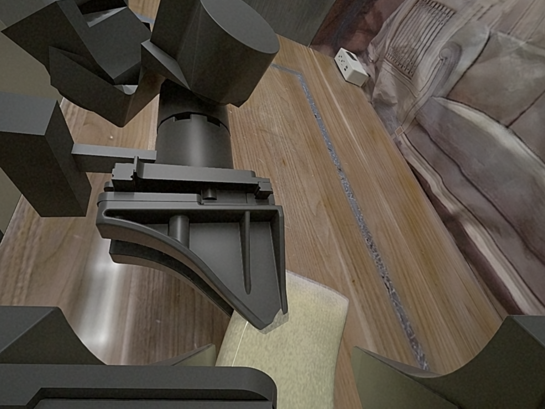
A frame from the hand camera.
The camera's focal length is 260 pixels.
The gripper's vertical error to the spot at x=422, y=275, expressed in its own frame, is 0.176 m down.
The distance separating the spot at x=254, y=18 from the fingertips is 0.211 m.
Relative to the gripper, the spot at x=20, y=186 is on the left.
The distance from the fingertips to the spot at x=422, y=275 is 0.422 m.
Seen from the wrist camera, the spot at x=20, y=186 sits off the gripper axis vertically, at 0.083 m up.
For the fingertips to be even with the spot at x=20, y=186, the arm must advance 0.040 m.
